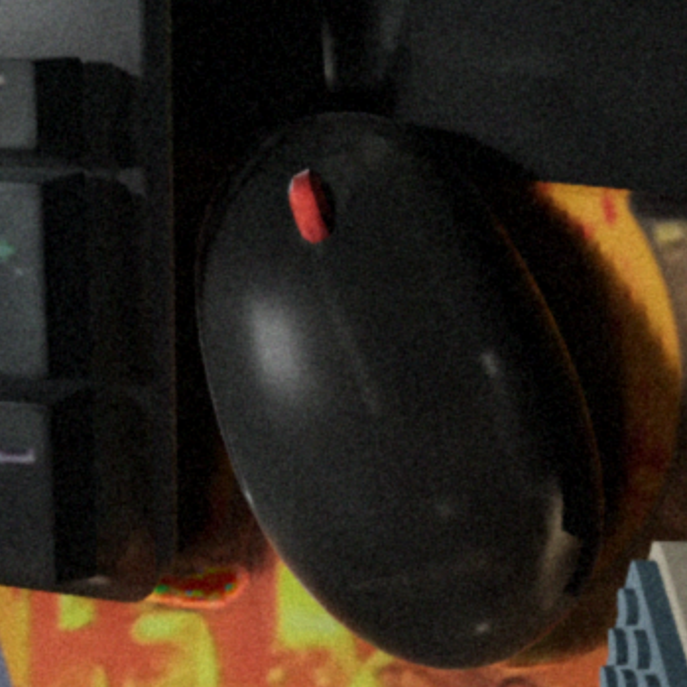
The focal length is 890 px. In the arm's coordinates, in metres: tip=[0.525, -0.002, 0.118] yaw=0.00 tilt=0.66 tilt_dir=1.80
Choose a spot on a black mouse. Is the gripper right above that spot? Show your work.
Black mouse: at (467, 461)
Going straight down, the gripper lands at: (352, 449)
Error right in the picture ≈ 0.019 m
Error up in the picture ≈ -0.002 m
Picture right, in the arm's axes = (cos(yaw), sin(yaw)) = (cos(0.00), sin(0.00)) = (1.000, 0.000)
Picture up, in the arm's axes = (-sin(yaw), cos(yaw)) = (0.000, 1.000)
Move = error right · picture right + error up · picture up = 0.019 · (1.000, 0.000) + (-0.002) · (0.000, 1.000) = (0.019, -0.002) m
Target = tip + move = (0.525, -0.002) + (0.019, -0.002) = (0.544, -0.004) m
Length of the move = √(0.019² + (-0.002)²) = 0.019 m
Lined up (within 0.02 m)? 0.019 < 0.02, so yes
